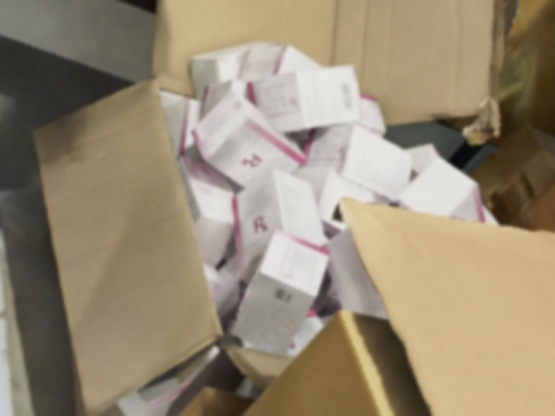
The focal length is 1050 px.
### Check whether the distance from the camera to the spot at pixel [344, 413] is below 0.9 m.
Yes.

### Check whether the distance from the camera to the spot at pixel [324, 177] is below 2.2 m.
Yes.

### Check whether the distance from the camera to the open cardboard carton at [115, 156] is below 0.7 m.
No.

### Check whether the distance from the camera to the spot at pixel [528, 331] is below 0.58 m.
No.

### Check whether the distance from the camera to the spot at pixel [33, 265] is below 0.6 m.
No.

